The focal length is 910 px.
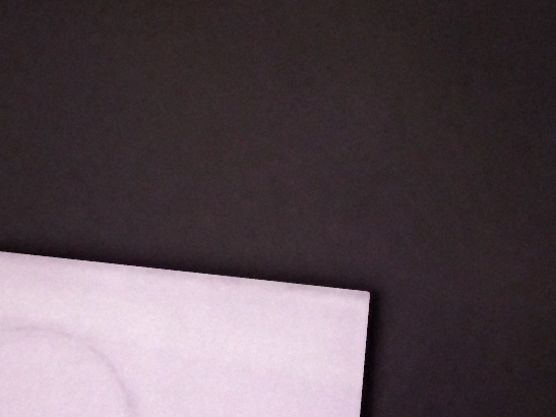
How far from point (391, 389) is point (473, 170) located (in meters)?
0.069

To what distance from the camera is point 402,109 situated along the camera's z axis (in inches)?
10.92

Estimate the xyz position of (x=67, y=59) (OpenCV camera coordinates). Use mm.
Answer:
(-65, -46, 282)

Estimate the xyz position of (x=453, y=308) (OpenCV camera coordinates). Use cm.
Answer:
(5.0, 2.8, 26.0)

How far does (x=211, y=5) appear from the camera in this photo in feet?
0.942

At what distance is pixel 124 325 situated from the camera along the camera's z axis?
0.251 metres

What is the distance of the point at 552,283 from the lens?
26.3 cm

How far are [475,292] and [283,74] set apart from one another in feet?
0.284

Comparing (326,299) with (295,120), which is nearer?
(326,299)

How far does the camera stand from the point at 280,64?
281 mm

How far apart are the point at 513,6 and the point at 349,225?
0.289ft

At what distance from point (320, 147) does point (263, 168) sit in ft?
0.060

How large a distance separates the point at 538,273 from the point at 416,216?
0.124 ft

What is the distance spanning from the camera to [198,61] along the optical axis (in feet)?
0.924

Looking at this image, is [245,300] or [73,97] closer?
[245,300]

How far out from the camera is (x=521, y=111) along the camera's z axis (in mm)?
277

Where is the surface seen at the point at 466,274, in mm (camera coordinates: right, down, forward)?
(54, 19, 263)

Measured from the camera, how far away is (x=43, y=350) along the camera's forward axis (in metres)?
0.249

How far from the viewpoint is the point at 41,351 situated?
24.9 cm

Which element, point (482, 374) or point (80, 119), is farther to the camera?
point (80, 119)
